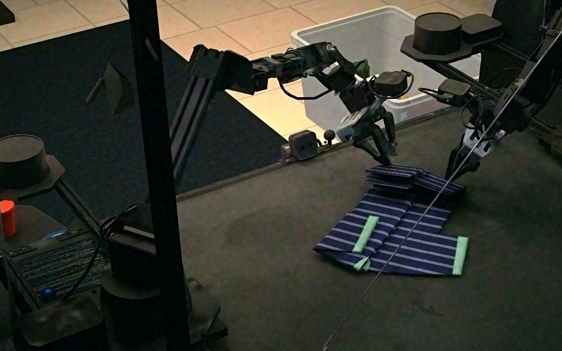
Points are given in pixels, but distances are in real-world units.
How far is the spot at pixel x=511, y=115 located from the spot at pixel x=224, y=54? Answer: 0.51 meters.
Which is farther out, the spot at pixel x=468, y=284 or the spot at pixel x=554, y=140? Answer: The spot at pixel x=554, y=140.
The spot at pixel x=468, y=284 and the spot at pixel x=554, y=140: distance? Answer: 0.45 meters.
